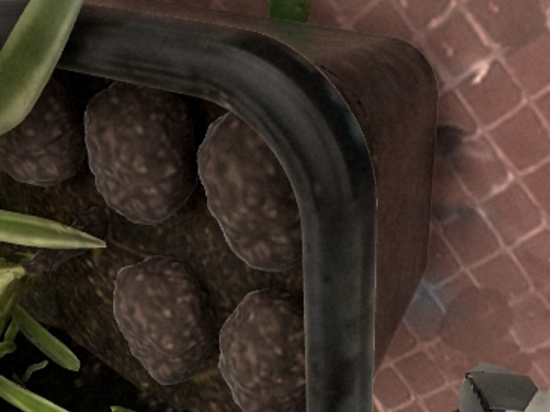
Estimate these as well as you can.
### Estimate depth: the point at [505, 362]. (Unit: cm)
38.2 centimetres or so.

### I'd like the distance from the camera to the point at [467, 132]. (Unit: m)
Roughly 0.349 metres from the viewpoint.

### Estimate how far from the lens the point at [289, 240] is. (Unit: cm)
The camera is 26.7 centimetres from the point at [289, 240].

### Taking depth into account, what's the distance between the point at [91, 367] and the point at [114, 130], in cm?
They're about 13.2 centimetres apart.

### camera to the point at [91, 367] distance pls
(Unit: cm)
Depth: 37.5 centimetres.

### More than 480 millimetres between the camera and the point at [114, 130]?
Nope

